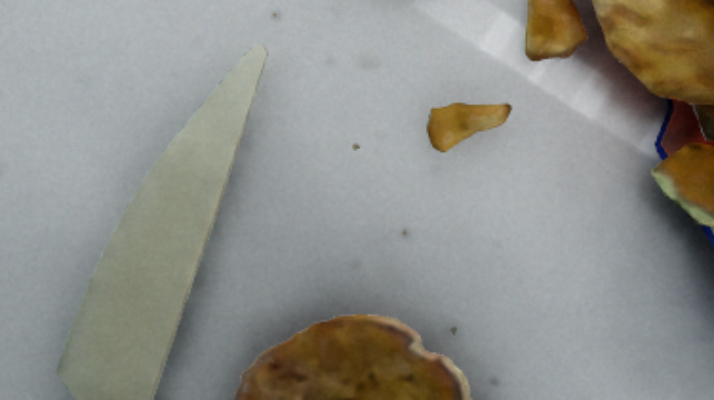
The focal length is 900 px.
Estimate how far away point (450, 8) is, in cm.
15.0
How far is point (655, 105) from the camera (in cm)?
15.0
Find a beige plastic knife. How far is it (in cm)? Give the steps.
Location: (105, 389)
Edges: (108, 240), (195, 270)
Span in the image = √((195 − 108)² + (270 − 240)²) = 92 px
Physical span ≈ 1.5 cm
Distance from the camera = focal length × physical span / span in the image = 900 × 1.5 / 92 = 14.7 cm
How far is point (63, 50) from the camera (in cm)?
14.9
